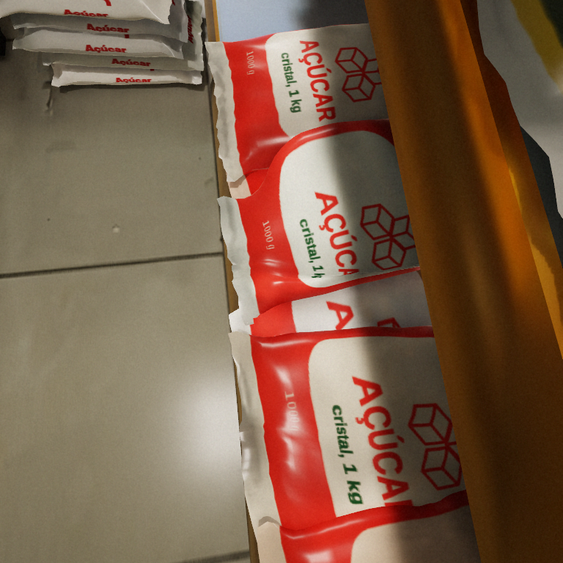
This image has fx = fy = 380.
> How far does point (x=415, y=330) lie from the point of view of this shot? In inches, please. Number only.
12.1
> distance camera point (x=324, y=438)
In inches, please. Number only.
10.9
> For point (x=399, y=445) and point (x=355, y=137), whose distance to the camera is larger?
point (x=355, y=137)
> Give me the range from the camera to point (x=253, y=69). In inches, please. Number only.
13.8
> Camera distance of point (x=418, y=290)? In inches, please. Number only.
12.7
